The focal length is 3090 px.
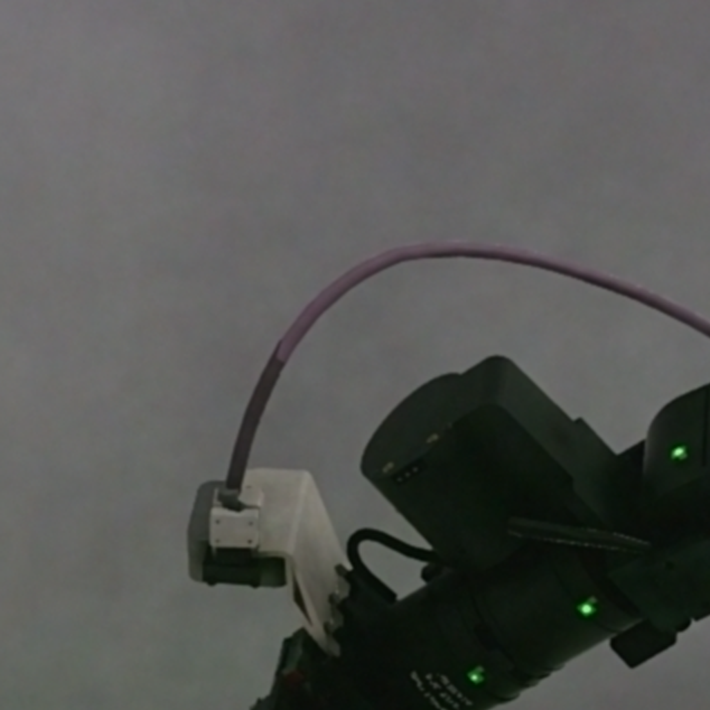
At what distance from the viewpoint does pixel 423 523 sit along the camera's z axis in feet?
3.894

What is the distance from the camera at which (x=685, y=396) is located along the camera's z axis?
1206mm

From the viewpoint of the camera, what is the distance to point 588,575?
1.188m

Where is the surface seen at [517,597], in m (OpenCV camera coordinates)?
(0.063, 0.094, 1.201)

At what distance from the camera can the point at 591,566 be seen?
119.4 centimetres

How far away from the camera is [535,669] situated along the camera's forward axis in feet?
3.990

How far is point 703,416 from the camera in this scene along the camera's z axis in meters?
1.186

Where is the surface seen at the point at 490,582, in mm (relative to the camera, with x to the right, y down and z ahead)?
(53, 89, 1209)

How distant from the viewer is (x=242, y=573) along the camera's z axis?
3.963 ft

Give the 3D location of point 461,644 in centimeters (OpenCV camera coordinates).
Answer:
(4.2, 11.4, 121.4)

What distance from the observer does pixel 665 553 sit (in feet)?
3.790

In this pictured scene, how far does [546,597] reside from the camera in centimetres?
119.6
